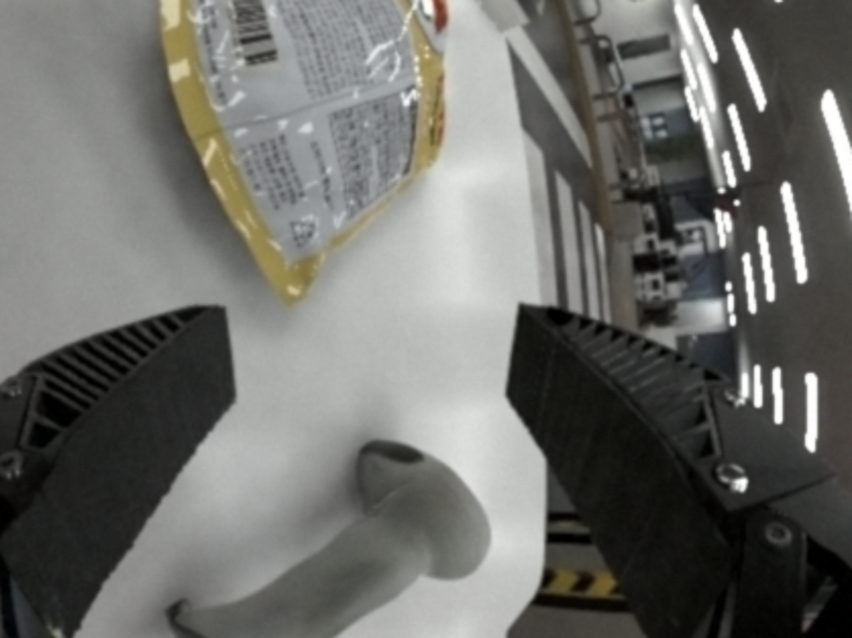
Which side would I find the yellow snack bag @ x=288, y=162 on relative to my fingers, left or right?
left
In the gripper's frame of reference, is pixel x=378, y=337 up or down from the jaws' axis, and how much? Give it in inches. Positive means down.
2.5
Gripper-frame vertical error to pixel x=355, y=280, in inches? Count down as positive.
1.0
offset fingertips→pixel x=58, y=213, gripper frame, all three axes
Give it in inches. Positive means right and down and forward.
(-4.4, -1.3, 1.2)
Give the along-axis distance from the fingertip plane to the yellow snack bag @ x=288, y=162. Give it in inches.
3.3
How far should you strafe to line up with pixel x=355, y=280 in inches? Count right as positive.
-0.5
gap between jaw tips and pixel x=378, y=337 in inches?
6.7
